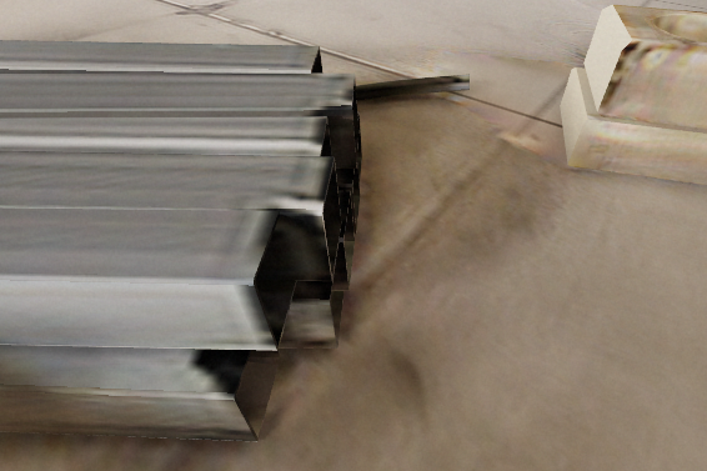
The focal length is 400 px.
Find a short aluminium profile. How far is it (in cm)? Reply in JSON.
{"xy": [90, 301], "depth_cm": 7.3}
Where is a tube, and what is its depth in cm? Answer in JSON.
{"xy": [100, 140], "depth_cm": 10.4}
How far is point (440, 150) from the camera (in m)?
0.188
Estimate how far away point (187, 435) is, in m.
0.093
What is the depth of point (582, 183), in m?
0.172
